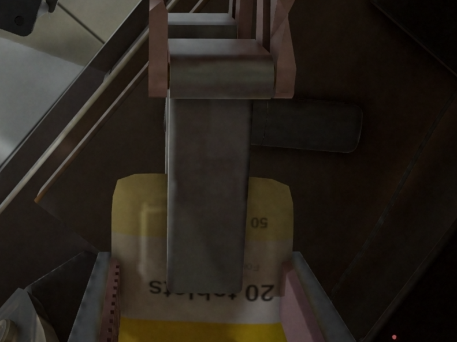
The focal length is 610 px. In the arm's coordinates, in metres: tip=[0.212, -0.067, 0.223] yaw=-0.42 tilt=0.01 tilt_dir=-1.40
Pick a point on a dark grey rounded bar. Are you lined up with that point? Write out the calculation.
Dark grey rounded bar: pixel (337, 132)
Spot straight below the gripper: (175, 102)
Offset right in the picture ≈ 0.112 m
Offset up in the picture ≈ -0.020 m
Picture right, in the arm's axes = (cos(yaw), sin(yaw)) = (cos(-0.42), sin(-0.42)) = (0.913, -0.408)
Picture up, in the arm's axes = (-sin(yaw), cos(yaw)) = (0.408, 0.913)
Move = offset right × picture right + offset up × picture up = 0.112 × (0.913, -0.408) + (-0.020) × (0.408, 0.913) = (0.094, -0.064) m
New position = tip + move = (0.212, -0.067) + (0.094, -0.064) = (0.306, -0.131) m
Length of the move = √(0.094² + (-0.064)²) = 0.114 m
Lined up (within 0.02 m)? 0.114 ≥ 0.02, so no
